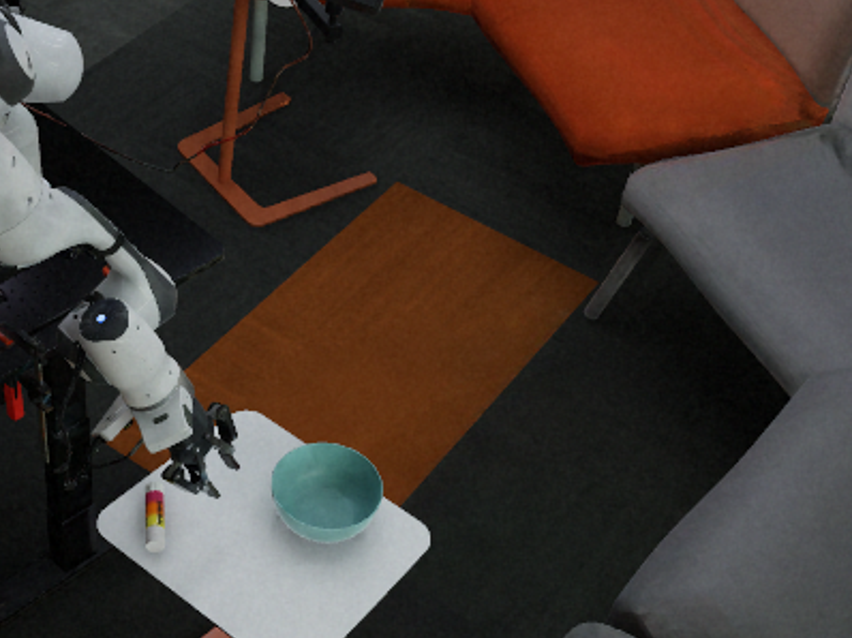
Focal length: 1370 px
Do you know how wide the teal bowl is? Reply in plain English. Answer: I'd estimate 0.17m.
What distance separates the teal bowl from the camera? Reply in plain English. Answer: Estimated at 2.14m.
